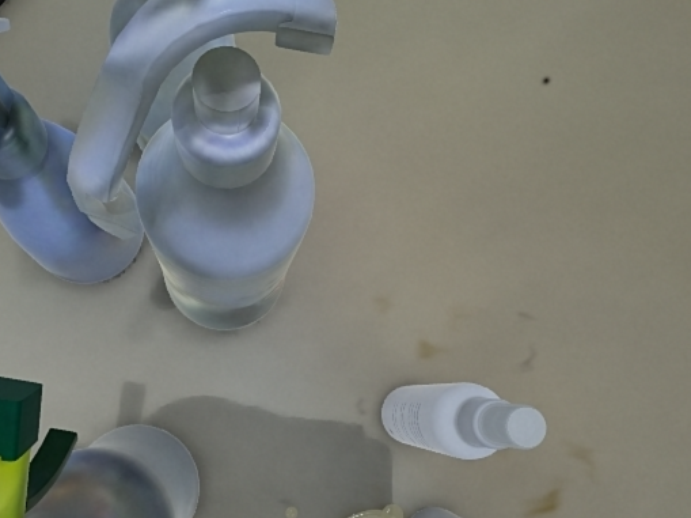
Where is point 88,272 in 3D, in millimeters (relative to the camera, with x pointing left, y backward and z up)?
(156, -287, -8)

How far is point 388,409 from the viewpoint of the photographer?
315mm

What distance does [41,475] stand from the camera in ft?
0.404

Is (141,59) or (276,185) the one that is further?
(276,185)

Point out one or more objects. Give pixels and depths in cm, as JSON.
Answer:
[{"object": "translucent spray bottle", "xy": [192, 239], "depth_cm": 18.3}]

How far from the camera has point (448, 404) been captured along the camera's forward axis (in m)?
0.247

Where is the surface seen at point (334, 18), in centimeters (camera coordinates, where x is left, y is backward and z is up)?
(0.5, -12.4, 5.1)

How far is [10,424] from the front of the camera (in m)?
0.093

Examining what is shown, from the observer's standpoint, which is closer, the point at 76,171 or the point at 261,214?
the point at 76,171

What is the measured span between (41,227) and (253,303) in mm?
112

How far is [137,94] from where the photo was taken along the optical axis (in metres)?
0.121

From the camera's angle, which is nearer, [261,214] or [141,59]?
[141,59]

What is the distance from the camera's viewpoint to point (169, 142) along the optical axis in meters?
0.174

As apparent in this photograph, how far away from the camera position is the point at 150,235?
191 millimetres

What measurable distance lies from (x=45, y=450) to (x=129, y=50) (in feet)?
0.369

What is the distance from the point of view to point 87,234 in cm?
25.3

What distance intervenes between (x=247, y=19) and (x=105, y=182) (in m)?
0.052

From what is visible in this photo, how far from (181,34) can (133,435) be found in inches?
8.67
